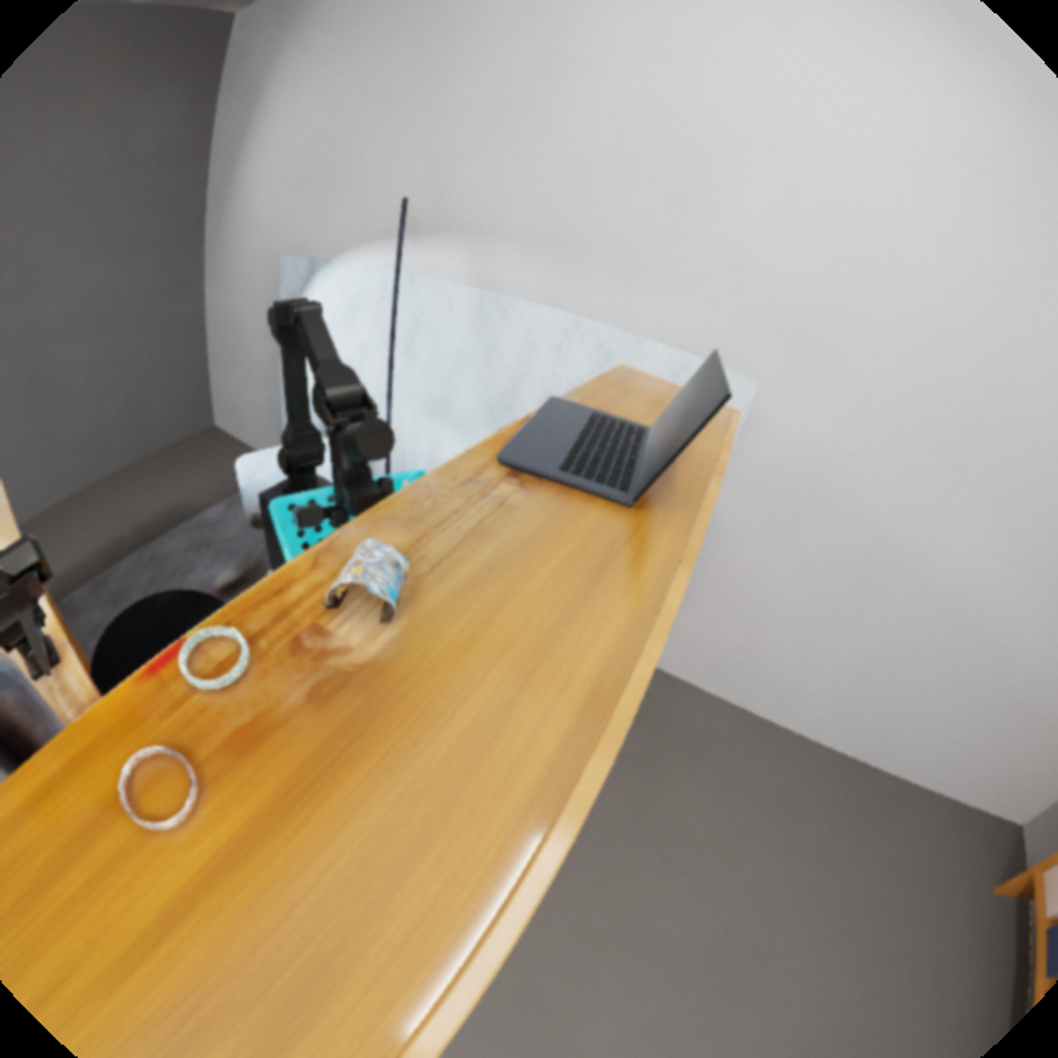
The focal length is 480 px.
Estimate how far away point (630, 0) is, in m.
0.792
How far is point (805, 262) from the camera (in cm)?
103.4
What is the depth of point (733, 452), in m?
1.409
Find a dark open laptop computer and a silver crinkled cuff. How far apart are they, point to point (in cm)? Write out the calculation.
Dark open laptop computer: at (556, 435), depth ≈ 80.5 cm
Silver crinkled cuff: at (376, 567), depth ≈ 42.5 cm
Offset in the image plane ≈ 27.0 cm
Depth offset = 80.5 - 42.5 = 38.0 cm
Total distance = √(offset in the image plane² + depth offset²) = √(27.0² + 38.0²) = 46.6 cm
